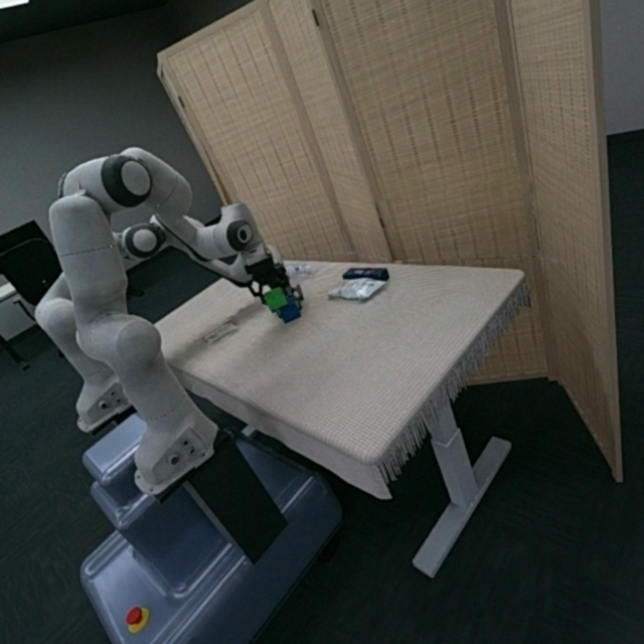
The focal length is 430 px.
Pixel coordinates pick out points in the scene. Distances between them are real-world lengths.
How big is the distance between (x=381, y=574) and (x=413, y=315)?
2.773 ft

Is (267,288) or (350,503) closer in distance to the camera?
(350,503)

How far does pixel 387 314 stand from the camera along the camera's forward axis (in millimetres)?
1266

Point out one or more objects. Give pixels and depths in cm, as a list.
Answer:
- white snack bag [354, 286]: 143.3 cm
- dark blue long box [374, 272]: 145.1 cm

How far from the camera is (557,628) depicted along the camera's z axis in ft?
3.583

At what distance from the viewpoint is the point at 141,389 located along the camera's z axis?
36.34 inches

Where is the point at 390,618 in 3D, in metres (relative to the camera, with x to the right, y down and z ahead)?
(0.203, 0.871, 1.251)

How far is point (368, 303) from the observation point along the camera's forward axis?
4.481 feet

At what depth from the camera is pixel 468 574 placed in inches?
50.17

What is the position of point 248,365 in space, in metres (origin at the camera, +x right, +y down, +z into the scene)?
(-0.228, 0.135, 1.315)

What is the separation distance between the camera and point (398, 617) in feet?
4.087

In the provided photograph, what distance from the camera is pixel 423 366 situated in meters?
1.009

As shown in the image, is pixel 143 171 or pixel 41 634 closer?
pixel 143 171

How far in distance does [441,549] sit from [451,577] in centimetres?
7.6

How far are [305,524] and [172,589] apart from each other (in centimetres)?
41.2

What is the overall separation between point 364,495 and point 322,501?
0.328 m

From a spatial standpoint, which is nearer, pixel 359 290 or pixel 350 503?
pixel 359 290

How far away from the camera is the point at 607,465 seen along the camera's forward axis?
139.3 cm
